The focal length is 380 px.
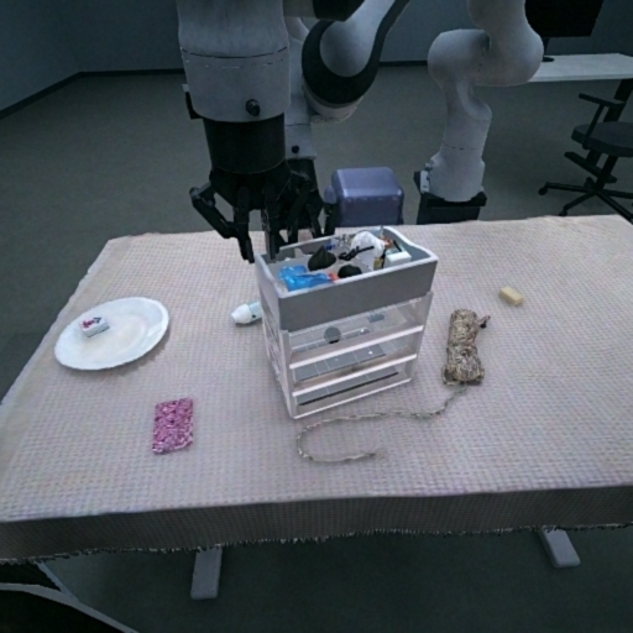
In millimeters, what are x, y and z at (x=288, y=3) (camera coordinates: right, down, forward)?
(-25, -278, 335)

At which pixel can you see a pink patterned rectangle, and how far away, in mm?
(166, 422), 581 mm

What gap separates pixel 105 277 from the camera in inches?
34.27

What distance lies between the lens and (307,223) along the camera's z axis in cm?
62.7

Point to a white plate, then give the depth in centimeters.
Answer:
(140, 336), 71.9 centimeters

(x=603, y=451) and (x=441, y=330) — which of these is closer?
(x=603, y=451)

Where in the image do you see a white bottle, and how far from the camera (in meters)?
(247,312), 0.725 meters

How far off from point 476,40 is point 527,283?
1.864ft

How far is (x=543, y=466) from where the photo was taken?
1.722 ft

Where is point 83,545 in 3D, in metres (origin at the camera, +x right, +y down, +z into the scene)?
(-0.339, 0.334, 0.549)

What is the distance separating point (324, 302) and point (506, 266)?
2.005 feet

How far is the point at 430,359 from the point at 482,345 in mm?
106

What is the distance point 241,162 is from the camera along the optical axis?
34.5 centimetres

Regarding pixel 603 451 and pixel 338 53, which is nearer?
pixel 338 53

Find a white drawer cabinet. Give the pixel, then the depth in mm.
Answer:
(357,304), 477 mm

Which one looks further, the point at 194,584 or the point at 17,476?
the point at 194,584

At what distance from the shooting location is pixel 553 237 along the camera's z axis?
3.154 feet

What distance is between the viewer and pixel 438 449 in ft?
1.790

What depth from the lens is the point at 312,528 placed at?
0.545 meters

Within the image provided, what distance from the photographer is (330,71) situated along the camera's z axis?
1.549 feet

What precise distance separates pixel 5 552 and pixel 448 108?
125.5 cm
